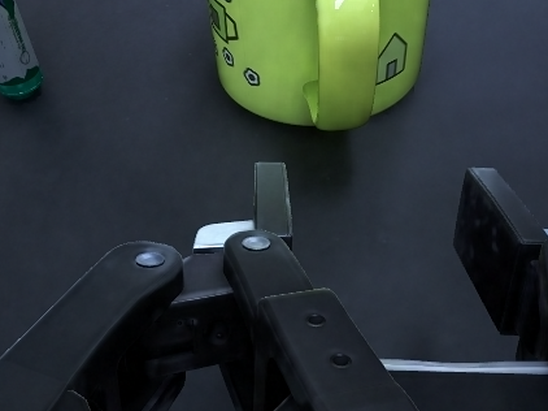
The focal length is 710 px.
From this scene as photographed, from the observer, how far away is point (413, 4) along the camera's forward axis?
247 millimetres

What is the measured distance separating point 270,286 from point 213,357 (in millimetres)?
21

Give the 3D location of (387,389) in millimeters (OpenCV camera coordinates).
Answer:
(14, 22, 86)

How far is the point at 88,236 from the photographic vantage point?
0.782 feet

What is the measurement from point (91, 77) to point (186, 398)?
6.32 inches

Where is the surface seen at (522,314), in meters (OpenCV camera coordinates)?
(0.047, 0.021, 0.137)

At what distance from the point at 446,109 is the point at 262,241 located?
16.8cm

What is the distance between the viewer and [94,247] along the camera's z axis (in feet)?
0.77

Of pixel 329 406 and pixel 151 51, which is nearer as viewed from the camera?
pixel 329 406

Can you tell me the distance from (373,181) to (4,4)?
0.497ft

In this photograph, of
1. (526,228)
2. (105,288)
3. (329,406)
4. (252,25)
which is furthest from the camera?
(252,25)

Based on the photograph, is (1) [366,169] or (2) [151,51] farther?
(2) [151,51]

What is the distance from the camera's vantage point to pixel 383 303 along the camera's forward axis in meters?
0.21

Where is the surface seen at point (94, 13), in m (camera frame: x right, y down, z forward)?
(-0.086, -0.092, 0.336)

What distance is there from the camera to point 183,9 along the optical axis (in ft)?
1.10

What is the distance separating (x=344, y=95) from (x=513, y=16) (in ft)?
0.46

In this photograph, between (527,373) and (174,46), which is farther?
(174,46)

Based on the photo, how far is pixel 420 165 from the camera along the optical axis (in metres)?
0.25

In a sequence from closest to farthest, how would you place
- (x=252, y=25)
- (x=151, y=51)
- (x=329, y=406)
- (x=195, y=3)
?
(x=329, y=406), (x=252, y=25), (x=151, y=51), (x=195, y=3)

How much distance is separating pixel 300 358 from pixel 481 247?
78 millimetres

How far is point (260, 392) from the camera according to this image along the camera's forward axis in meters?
0.11

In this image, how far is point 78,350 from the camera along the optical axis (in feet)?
0.32

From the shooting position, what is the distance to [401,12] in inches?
9.61
